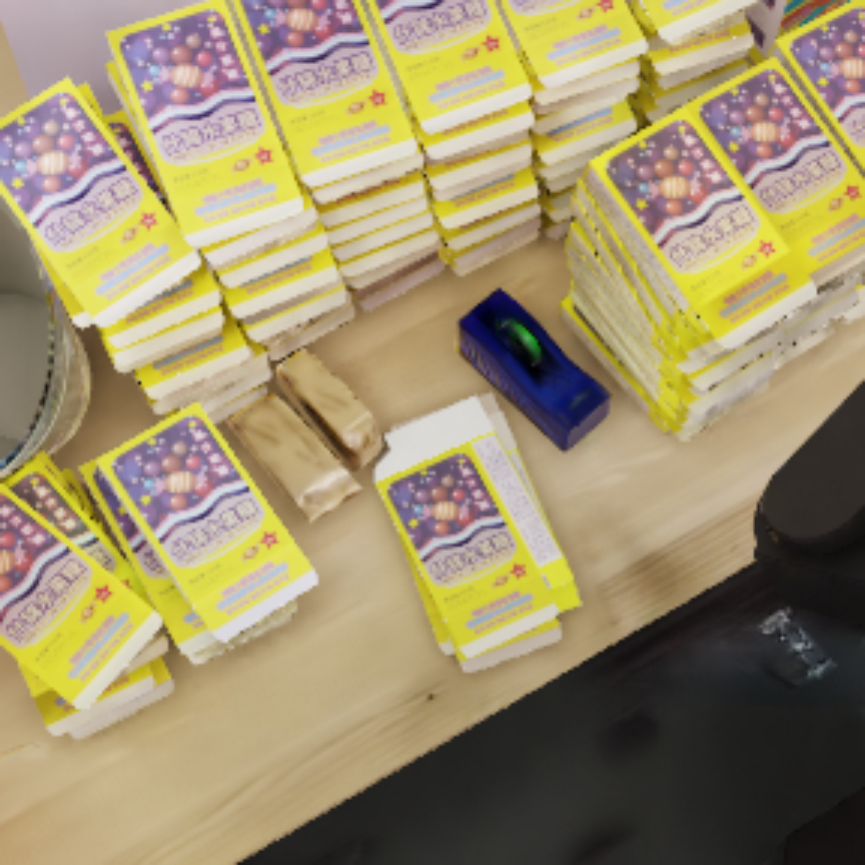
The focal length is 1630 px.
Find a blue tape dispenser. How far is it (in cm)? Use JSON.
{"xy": [563, 409], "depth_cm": 152.8}
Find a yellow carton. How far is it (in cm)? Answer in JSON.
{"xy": [256, 551], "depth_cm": 134.3}
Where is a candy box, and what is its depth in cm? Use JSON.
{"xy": [458, 488], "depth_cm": 153.0}
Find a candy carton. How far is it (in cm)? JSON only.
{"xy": [52, 632], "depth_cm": 130.7}
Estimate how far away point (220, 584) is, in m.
1.329
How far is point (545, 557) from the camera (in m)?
1.502
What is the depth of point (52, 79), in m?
1.576
